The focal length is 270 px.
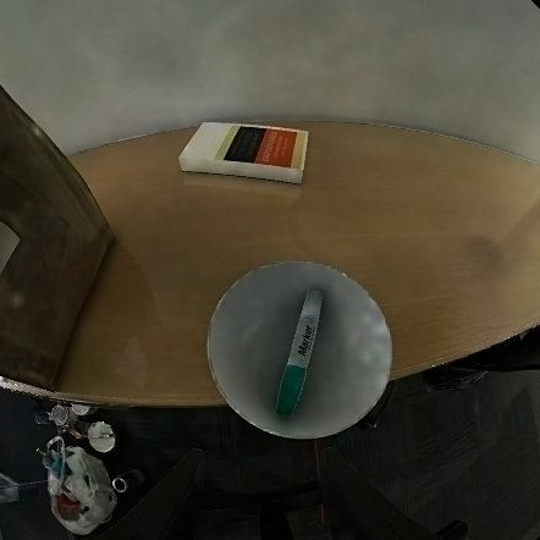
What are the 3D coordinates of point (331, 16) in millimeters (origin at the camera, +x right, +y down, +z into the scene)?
(127, -486, 340)

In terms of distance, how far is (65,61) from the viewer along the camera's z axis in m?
0.31

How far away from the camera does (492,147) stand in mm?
619

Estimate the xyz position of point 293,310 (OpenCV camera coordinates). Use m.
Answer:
(0.028, 0.047, 0.305)

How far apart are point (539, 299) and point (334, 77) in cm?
62.5

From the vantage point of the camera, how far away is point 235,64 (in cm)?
42.1

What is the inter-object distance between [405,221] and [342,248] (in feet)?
0.44

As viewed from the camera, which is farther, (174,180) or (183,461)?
(174,180)

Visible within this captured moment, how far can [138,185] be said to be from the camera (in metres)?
0.42

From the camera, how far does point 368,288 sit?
1.098 ft

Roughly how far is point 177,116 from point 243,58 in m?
0.20

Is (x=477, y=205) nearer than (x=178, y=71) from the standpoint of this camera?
No

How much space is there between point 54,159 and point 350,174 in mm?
454

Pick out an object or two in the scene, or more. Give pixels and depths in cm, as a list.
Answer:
- lumpy whitish-grey bag (76, 479): 60.3 cm
- marker (310, 314): 27.0 cm
- book (257, 143): 43.4 cm

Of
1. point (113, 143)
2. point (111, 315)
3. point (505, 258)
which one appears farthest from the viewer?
point (113, 143)

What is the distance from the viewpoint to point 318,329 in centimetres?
29.9

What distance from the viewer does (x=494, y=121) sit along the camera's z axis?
53.0 cm

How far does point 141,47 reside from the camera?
1.128 ft
